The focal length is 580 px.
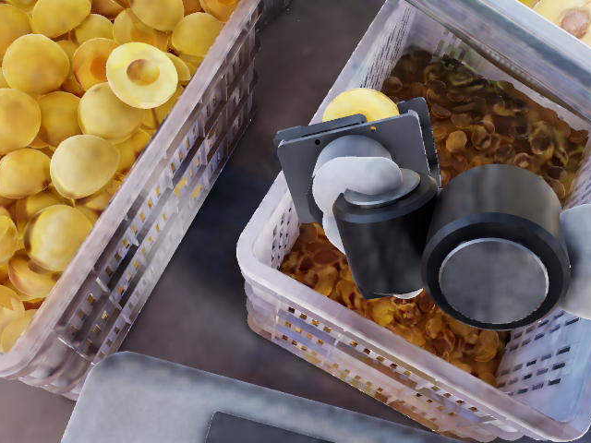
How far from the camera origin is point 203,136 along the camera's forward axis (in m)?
0.716

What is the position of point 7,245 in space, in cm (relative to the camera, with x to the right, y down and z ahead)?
(-26.9, 2.2, 54.6)

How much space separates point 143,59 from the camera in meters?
0.594

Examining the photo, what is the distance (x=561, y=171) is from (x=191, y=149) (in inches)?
20.66

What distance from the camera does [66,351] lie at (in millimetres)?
605

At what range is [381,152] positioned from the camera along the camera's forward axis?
0.388 meters

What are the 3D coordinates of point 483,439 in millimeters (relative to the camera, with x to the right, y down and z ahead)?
(219, 255, 669)

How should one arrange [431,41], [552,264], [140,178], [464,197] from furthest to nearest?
[431,41] → [140,178] → [464,197] → [552,264]

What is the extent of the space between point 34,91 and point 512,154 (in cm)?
60.7

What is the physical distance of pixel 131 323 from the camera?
76.7cm

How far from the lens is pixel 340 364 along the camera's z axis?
0.692m

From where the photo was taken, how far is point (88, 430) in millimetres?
542

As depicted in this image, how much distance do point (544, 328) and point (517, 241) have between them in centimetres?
48.4

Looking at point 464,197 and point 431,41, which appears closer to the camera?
point 464,197

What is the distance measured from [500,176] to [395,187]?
0.053 m

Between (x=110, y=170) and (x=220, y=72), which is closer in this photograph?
(x=110, y=170)

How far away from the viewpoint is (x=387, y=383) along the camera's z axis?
686 mm
